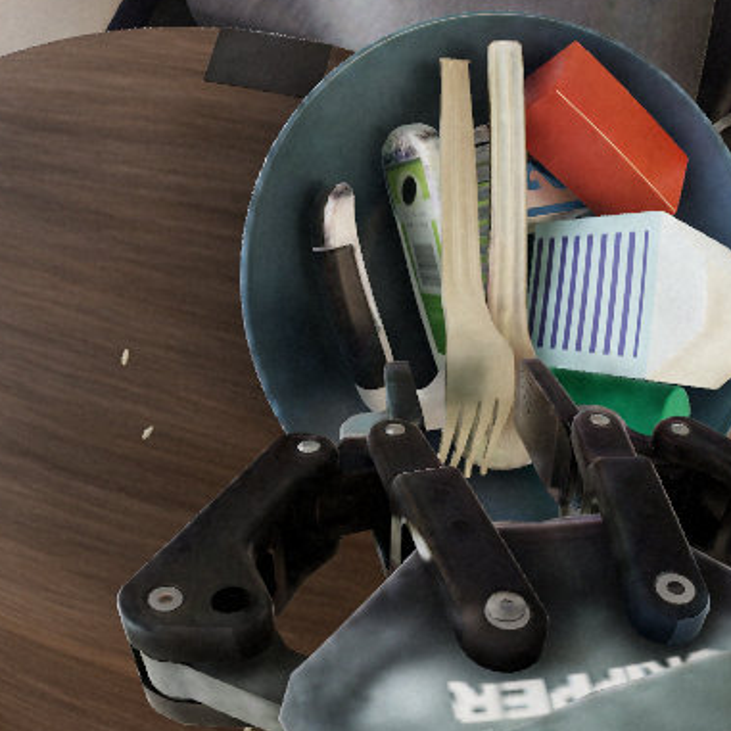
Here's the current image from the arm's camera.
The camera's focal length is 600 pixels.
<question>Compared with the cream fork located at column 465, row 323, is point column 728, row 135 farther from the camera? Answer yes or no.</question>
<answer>Yes</answer>
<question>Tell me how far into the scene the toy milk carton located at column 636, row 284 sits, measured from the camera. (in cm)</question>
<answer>It's about 16.5cm away.</answer>
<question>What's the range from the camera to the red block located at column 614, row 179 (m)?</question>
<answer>The red block located at column 614, row 179 sits about 0.177m away.</answer>
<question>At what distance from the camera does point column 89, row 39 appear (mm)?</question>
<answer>About 227mm.</answer>
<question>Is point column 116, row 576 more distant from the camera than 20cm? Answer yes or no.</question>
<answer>Yes</answer>
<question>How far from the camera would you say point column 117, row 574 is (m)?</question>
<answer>It's roughly 0.243m from the lens.</answer>
